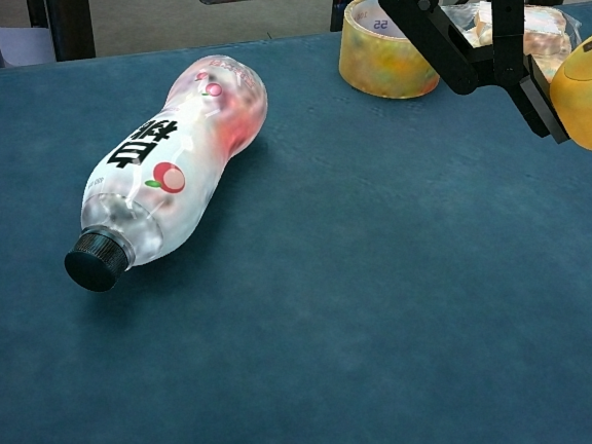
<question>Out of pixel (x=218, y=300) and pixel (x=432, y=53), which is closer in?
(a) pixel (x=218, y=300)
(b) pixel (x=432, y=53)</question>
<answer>(b)</answer>
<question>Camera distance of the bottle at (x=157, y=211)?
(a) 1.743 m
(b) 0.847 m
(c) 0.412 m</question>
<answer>(c)</answer>
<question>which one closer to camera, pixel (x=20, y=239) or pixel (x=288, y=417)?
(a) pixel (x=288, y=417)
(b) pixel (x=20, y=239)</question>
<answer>(a)</answer>
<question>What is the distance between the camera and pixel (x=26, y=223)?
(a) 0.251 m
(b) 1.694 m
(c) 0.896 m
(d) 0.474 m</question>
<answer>(d)</answer>
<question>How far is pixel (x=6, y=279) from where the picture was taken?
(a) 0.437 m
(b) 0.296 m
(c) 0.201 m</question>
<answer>(a)</answer>
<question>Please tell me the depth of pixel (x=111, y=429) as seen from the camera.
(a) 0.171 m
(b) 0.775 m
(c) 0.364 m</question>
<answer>(c)</answer>
